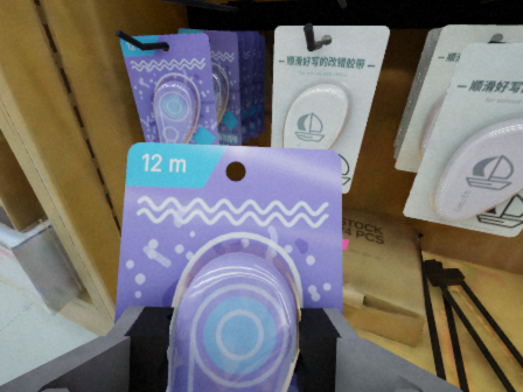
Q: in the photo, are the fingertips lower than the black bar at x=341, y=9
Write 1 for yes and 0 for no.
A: 1
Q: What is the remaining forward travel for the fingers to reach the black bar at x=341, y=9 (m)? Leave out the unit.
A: 0.192
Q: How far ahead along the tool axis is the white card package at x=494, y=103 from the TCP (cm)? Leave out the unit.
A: 6.5
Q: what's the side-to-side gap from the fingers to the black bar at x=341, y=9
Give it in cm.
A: 11.5 right
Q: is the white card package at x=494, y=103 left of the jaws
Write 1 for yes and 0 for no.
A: 0
